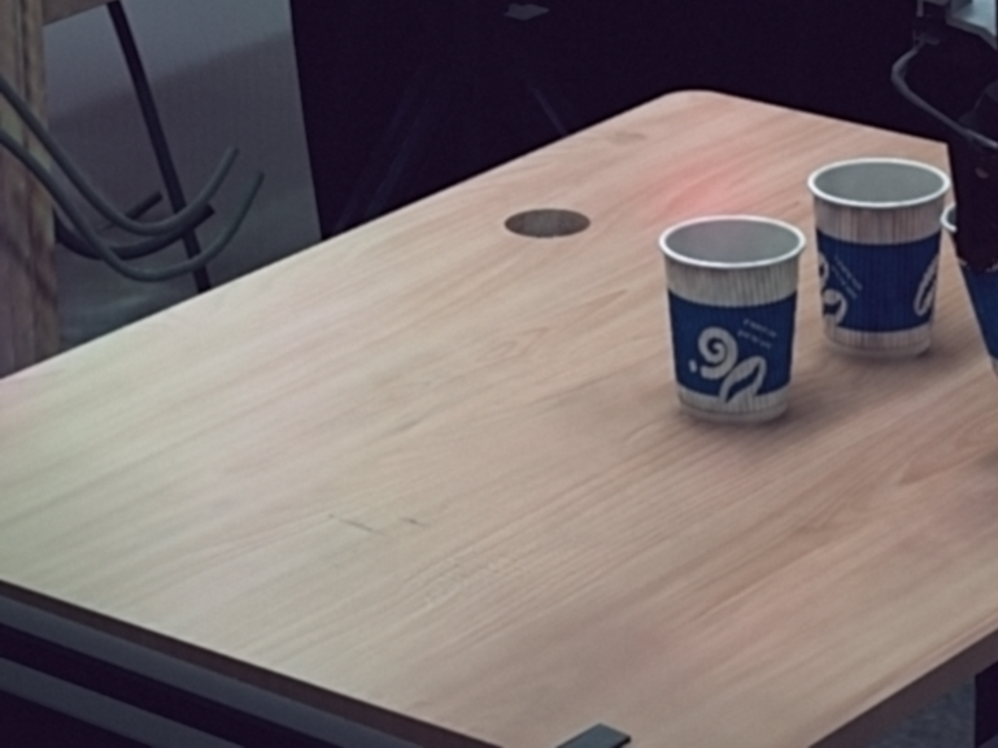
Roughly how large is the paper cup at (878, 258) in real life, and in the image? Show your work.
Actual span ~ 11.2 cm
Edges: (878, 158), (878, 360)
Apparent span = 360 - 158 = 202 px
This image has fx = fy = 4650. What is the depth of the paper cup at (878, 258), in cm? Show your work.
Depth = focal length * actual span / apparent span = 4650 * 11.2 / 202 = 257.8 cm
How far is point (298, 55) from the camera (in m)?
3.845
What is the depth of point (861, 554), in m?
2.247
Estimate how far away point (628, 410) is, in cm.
242.3
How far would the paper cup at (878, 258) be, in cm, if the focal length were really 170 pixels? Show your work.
Depth = focal length * actual span / apparent span = 170 * 11.2 / 202 = 9.4 cm
